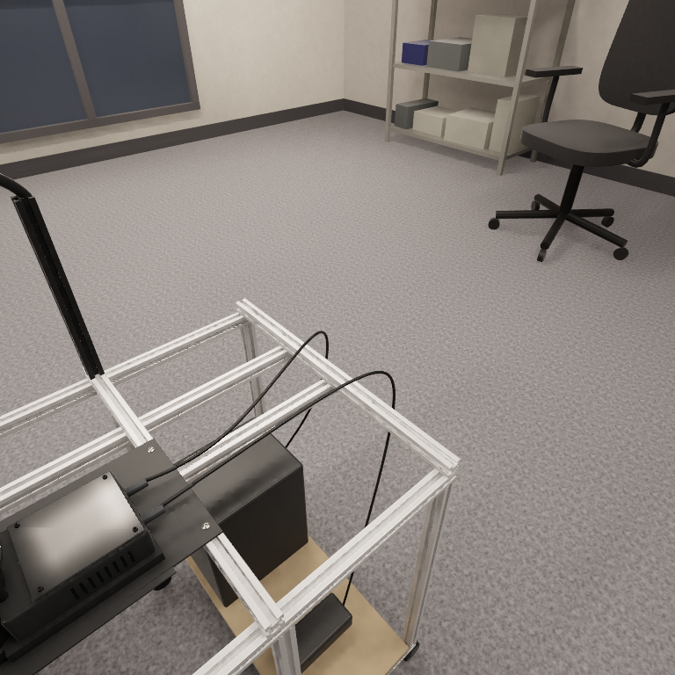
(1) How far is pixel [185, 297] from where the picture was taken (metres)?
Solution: Around 1.946 metres.
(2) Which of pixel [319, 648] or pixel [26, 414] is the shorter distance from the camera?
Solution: Pixel [26, 414].
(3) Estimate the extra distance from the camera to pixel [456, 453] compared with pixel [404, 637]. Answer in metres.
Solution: Around 0.456 metres.
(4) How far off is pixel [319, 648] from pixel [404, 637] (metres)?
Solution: Around 0.155 metres.
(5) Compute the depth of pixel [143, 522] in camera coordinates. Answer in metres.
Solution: Around 0.452 metres.
